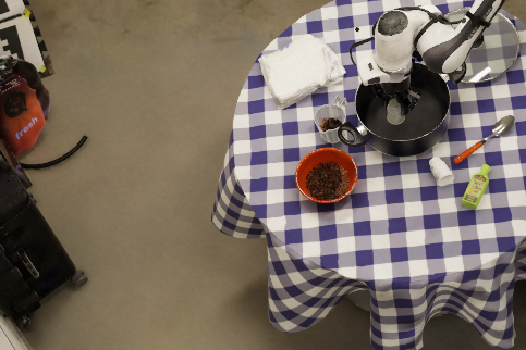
Comparing the capped shaker located at (395, 114) with the black suitcase, the nearer to the camera is the capped shaker.
Seen from the camera, the green bottle lies at a depth of 3.0 m.
The actual distance between the capped shaker located at (395, 114) and the black suitcase located at (27, 247) is close to 1.2 m.
